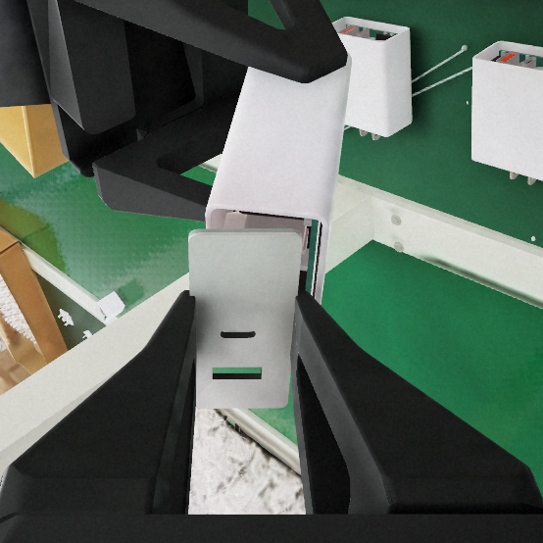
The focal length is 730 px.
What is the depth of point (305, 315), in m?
0.143
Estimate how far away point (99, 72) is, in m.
0.228
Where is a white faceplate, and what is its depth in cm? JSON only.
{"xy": [266, 268], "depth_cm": 15.0}
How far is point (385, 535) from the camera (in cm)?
8.3
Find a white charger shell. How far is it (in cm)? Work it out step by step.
Pixel: (509, 105)
Edges: (528, 184), (531, 45)
Span in the image = sqrt((531 - 528)**2 + (184 - 45)**2) = 139 px
Real span ~ 7.5 cm
Distance from the camera = focal length * real span / span in the image = 730 * 7.5 / 139 = 39.4 cm
